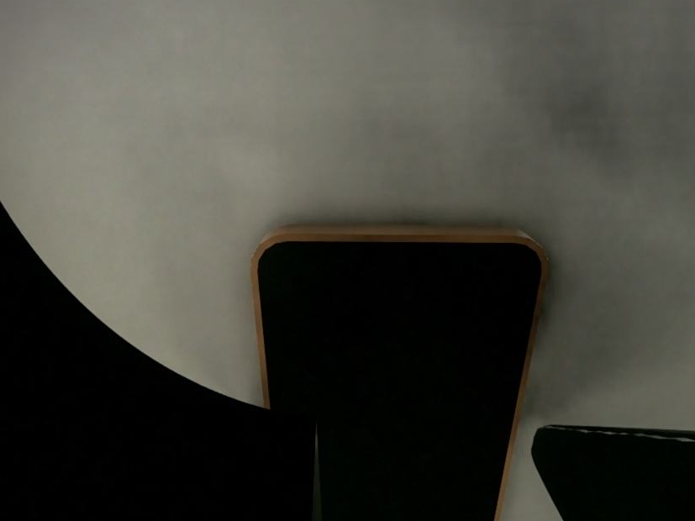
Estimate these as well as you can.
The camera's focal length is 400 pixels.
Input: Camera-to-spot at (289, 186) range?
A: 2.2 inches
B: 4.1 inches
Output: B
Input: Distance from camera to the spot at (439, 443) minus distance to the spot at (350, 160): what is it?
Output: 0.8 inches
Input: If I'm looking through this camera, how far away is the spot at (99, 2)?
A: 5.6 inches
B: 2.3 inches
C: 3.6 inches
D: 1.5 inches
Output: C
